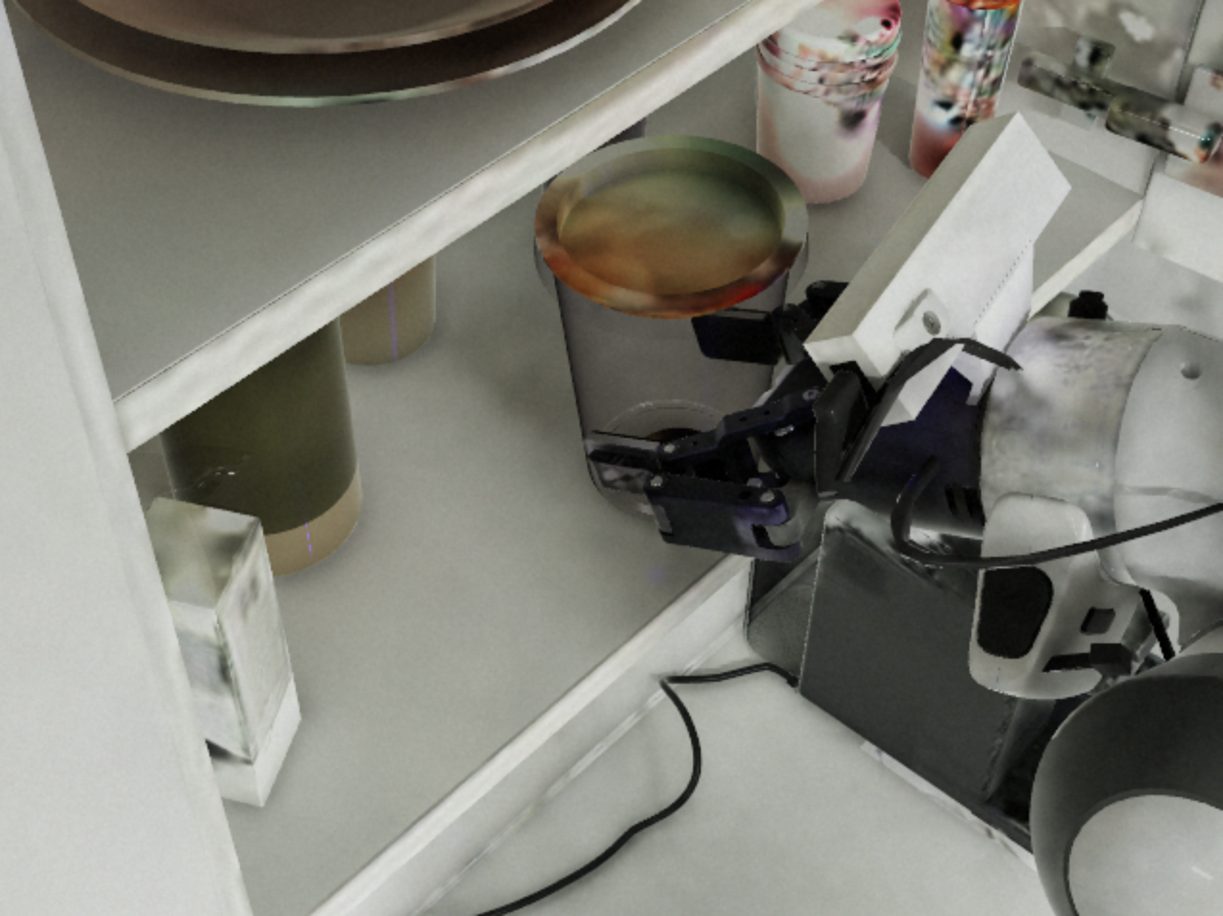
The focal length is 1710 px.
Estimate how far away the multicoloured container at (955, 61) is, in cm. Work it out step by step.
Actual size: about 4.0 cm
Edges: (921, 57), (1007, 67)
Size in the image = sqrt((1007 - 921)^2 + (67 - 57)^2) = 87 px
Depth = focal length * actual size / size in the image = 1710 * 4.0 / 87 = 78.6 cm
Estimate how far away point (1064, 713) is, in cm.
136.9
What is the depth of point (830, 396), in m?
0.51
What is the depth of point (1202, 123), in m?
0.79
